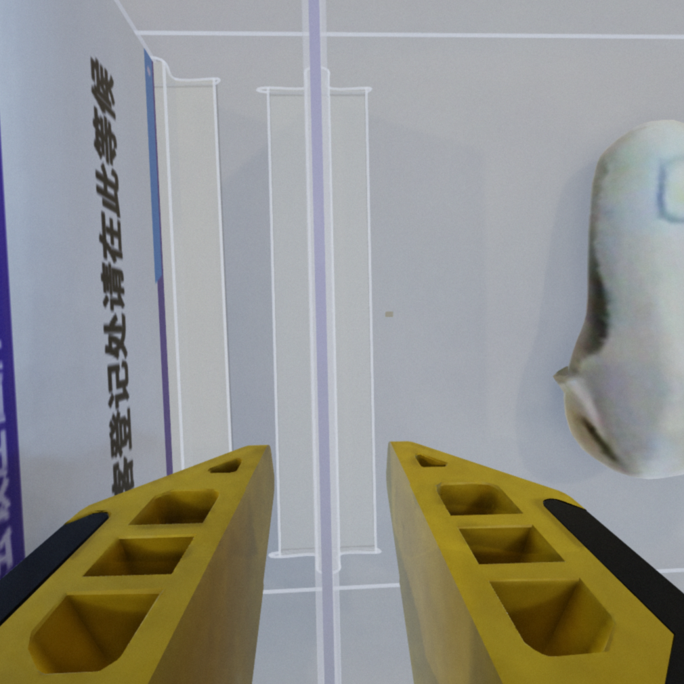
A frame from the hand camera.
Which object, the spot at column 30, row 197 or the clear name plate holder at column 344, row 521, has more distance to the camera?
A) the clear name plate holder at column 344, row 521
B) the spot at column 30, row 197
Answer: A) the clear name plate holder at column 344, row 521
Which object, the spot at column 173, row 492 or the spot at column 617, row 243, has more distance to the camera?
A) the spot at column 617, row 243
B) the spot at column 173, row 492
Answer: A) the spot at column 617, row 243
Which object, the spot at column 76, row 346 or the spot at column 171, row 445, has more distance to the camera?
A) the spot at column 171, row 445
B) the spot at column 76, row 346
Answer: A) the spot at column 171, row 445
